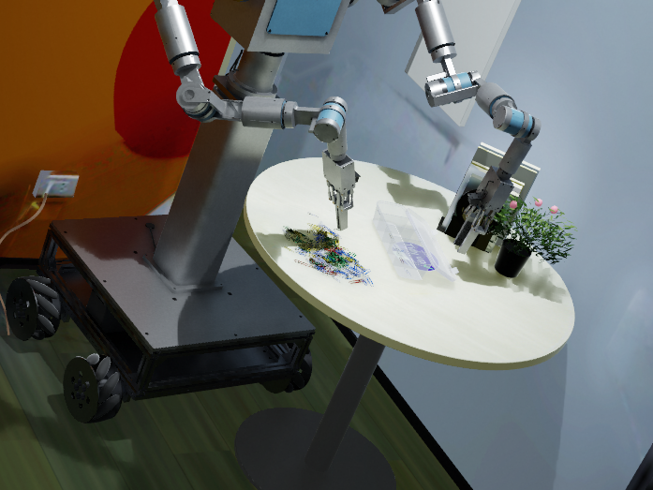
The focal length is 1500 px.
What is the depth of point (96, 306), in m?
4.109
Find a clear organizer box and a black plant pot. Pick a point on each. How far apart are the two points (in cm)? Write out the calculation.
Clear organizer box: at (408, 235), depth: about 384.7 cm
Black plant pot: at (509, 261), depth: about 388.9 cm
Offset across the image: about 27.3 cm
Depth offset = 388.9 - 384.7 = 4.2 cm
Total distance = sqrt(offset across the image^2 + depth offset^2) = sqrt(27.3^2 + 4.2^2) = 27.6 cm
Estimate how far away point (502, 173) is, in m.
3.698
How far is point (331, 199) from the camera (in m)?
3.696
